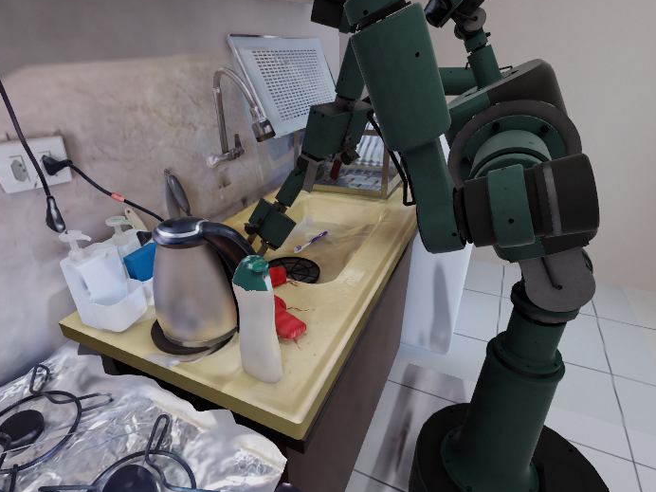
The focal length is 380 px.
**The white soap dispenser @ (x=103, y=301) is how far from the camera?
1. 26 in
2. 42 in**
1.

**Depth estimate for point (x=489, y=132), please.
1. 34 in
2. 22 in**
2.

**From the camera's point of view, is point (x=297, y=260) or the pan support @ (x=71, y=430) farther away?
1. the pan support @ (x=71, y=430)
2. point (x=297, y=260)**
2.

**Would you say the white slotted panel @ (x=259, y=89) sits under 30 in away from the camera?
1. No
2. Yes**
1.

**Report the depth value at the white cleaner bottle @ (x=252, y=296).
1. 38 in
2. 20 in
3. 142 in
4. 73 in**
2.

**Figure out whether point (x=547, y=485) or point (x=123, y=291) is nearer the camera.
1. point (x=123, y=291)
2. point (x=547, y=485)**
1.

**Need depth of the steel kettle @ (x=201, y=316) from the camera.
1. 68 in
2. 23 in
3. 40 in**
2.

